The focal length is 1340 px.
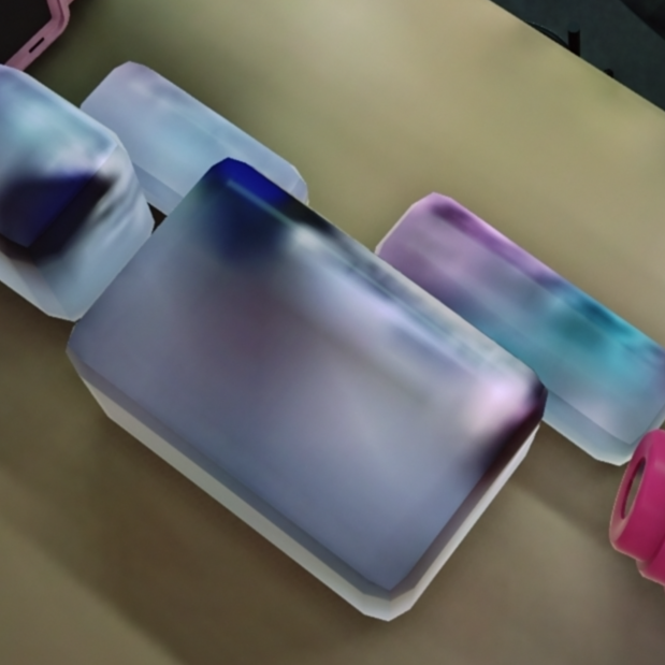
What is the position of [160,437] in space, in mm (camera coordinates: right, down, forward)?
(-30, 18, 232)

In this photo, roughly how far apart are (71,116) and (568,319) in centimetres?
9.9

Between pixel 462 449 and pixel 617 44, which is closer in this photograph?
pixel 462 449

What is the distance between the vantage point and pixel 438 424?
0.737ft

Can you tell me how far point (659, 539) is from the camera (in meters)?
0.231

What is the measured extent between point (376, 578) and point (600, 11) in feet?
1.528

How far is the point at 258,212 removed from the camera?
0.772 feet

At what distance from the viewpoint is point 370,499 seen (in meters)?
0.221

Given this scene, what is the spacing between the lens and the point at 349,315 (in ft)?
0.753

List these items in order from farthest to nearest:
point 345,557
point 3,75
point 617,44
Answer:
point 617,44 → point 3,75 → point 345,557

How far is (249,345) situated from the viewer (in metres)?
0.228

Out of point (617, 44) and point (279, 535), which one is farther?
point (617, 44)

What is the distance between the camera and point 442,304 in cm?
23.3

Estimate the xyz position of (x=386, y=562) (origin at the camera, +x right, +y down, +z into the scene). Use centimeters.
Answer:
(0.9, 3.7, 21.8)

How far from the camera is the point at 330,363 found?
0.227 meters

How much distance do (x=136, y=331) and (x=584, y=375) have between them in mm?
83

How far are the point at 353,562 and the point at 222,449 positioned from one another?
2.9 centimetres

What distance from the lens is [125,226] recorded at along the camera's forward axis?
25.7cm

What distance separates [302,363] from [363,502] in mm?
26

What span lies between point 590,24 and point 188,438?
18.16 inches

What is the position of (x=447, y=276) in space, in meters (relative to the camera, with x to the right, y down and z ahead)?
(0.022, -0.011, 0.254)

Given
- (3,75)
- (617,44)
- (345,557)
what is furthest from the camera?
(617,44)
